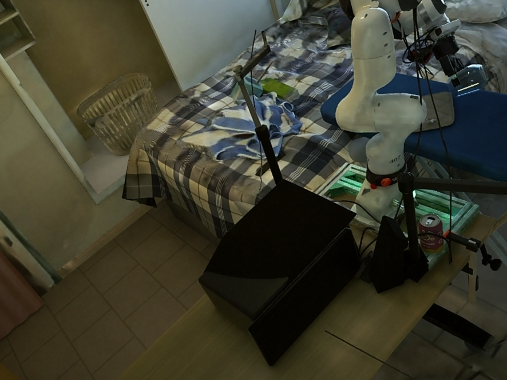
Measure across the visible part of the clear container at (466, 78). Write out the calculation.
True span ~ 8.3 cm
Edges: (462, 69), (473, 92)
Span in the image = sqrt((473 - 462)**2 + (92 - 69)**2) = 25 px
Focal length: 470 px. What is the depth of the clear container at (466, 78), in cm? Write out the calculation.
Depth = focal length * true span / span in the image = 470 * 8.3 / 25 = 156.0 cm
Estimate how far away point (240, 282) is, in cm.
142.0
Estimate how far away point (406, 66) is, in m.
2.318
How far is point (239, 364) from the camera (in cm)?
140.6
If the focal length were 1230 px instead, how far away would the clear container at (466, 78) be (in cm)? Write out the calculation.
Depth = focal length * true span / span in the image = 1230 * 8.3 / 25 = 408.4 cm
